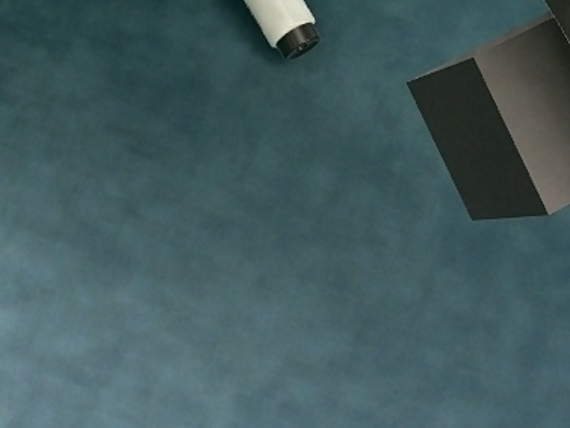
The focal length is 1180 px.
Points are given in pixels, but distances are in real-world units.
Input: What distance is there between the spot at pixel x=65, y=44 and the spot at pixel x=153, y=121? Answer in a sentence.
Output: Measured in 3D, the distance from the spot at pixel x=65, y=44 to the spot at pixel x=153, y=121 is 3.5 cm.
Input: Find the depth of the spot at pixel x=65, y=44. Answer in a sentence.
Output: The distance from the camera to the spot at pixel x=65, y=44 is 34.9 cm.
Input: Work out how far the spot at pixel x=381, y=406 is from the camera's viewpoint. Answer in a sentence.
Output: The depth at the spot at pixel x=381, y=406 is 34.1 cm.
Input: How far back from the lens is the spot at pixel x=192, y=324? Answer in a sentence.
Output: The photo places the spot at pixel x=192, y=324 at a depth of 33.6 cm.
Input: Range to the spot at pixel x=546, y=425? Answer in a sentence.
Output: In camera coordinates, the spot at pixel x=546, y=425 has a depth of 34.9 cm.
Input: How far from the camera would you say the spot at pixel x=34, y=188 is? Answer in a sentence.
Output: From the lens, the spot at pixel x=34, y=188 is about 33.7 cm away.
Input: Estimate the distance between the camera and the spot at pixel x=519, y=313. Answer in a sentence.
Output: From the lens, the spot at pixel x=519, y=313 is about 35.5 cm away.
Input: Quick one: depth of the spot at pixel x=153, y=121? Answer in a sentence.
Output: Relative to the camera, the spot at pixel x=153, y=121 sits at a depth of 34.8 cm.
